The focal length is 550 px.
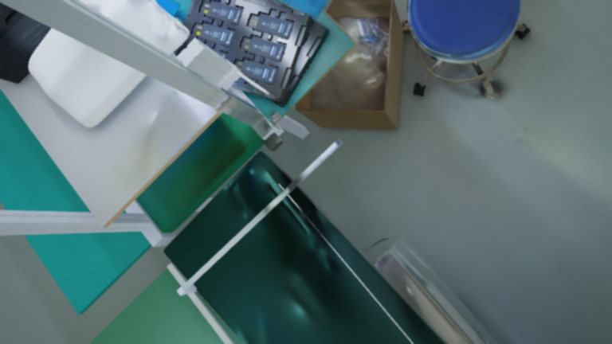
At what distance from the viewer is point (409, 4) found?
5.552 ft

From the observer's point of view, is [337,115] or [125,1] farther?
[337,115]

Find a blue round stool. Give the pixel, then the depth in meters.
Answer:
(457, 24), 1.626 meters

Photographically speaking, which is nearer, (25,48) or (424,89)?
(25,48)

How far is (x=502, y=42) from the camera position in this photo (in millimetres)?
1615

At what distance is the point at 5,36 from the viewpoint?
1228 millimetres

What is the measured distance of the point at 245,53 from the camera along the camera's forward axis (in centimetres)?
143.1

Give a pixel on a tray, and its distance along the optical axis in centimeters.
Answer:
(311, 50), 141.1 centimeters

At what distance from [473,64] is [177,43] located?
1.12 m

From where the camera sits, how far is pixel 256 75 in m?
1.42

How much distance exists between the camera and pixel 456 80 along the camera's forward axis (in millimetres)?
1929

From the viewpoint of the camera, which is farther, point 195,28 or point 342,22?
point 342,22

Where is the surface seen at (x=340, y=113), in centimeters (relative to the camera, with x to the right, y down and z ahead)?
(11.5, -19.4, 182.5)

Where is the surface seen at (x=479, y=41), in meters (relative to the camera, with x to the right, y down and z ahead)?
(0.507, -0.383, 1.610)

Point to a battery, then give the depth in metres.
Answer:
(234, 16), 1.454 metres

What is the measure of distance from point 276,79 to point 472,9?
65.0 centimetres

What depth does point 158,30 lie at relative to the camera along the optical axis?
3.967 feet

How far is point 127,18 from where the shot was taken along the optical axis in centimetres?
118.7

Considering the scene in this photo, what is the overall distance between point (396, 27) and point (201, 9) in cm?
72.0

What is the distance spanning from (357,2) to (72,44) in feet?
3.19
